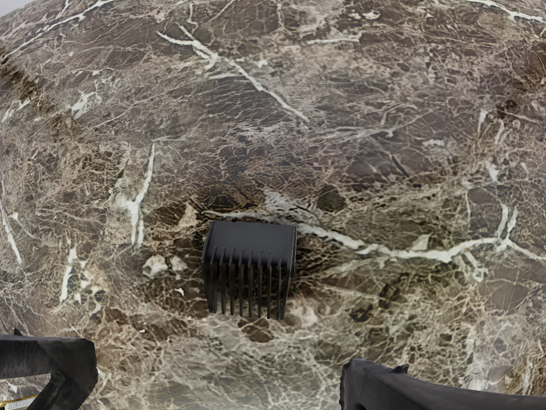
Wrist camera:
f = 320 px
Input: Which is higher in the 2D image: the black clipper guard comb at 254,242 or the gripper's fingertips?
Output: the black clipper guard comb at 254,242
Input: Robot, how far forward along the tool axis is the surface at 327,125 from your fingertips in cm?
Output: 12.4
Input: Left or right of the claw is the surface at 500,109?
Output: right
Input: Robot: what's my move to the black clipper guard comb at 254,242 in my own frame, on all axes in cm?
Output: right: 0.7; up: 2.5; forward: 8.8
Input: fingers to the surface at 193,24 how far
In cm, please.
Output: 27.1
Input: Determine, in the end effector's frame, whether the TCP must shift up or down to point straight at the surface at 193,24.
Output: up
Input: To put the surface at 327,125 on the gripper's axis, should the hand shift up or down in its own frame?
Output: up
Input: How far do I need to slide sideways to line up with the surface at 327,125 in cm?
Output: right: 5.1
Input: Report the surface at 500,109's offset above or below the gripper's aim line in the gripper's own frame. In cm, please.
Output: up: 11.0
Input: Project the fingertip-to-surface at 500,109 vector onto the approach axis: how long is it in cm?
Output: 12.0
